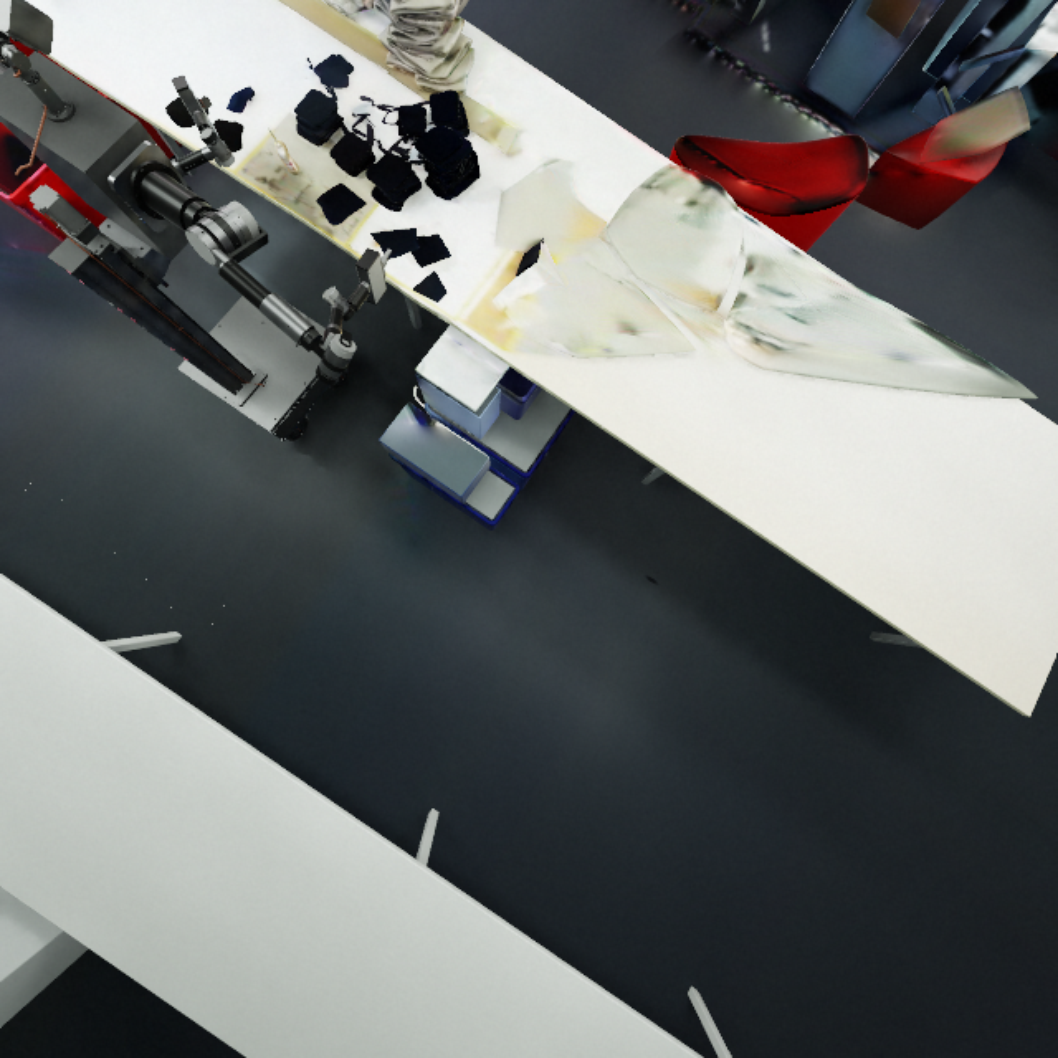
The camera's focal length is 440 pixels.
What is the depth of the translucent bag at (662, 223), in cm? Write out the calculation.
Real span ≈ 52.9 cm
Opposite edges: (622, 203), (737, 260)
Span in pixels = √((737 − 622)² + (260 − 203)²) = 128 px
Depth = focal length × real span / span in pixels = 440 × 52.9 / 128 = 181.8 cm
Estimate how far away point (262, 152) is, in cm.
173.5
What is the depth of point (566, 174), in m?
1.84
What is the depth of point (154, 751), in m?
1.43
